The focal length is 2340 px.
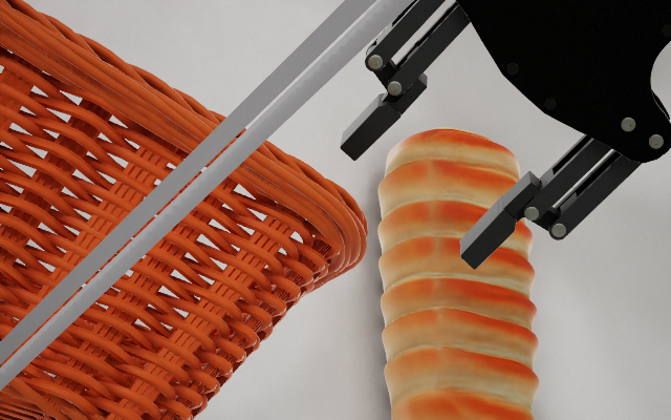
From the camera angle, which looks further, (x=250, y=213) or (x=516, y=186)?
(x=516, y=186)

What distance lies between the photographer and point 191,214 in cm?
68.7

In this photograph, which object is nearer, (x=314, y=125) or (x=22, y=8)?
(x=22, y=8)

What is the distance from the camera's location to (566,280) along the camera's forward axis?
3.326 ft

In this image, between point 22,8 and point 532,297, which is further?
point 532,297

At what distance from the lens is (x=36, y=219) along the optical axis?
671mm

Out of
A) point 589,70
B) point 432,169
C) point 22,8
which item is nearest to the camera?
point 22,8

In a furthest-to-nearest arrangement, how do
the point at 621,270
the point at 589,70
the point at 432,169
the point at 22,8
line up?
the point at 621,270, the point at 432,169, the point at 589,70, the point at 22,8

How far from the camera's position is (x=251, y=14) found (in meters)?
0.99

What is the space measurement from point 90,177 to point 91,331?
4.4 cm

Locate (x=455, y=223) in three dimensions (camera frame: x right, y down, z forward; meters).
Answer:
(0.048, 0.005, 0.943)

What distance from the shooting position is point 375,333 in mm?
956

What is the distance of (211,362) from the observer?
0.69 meters

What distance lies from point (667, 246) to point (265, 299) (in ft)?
1.28

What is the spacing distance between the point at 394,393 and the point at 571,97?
241 millimetres

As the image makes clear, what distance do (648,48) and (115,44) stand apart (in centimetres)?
29.9

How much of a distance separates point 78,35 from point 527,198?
0.507 ft

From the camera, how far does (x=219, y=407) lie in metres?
0.91

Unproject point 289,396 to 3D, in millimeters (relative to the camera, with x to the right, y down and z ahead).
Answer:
(-18, 73, 925)

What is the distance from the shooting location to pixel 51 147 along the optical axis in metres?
0.67

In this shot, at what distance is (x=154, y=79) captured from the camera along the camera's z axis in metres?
0.68

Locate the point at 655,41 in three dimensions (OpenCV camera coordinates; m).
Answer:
(0.098, -0.051, 0.714)

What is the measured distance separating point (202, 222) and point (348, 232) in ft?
0.15
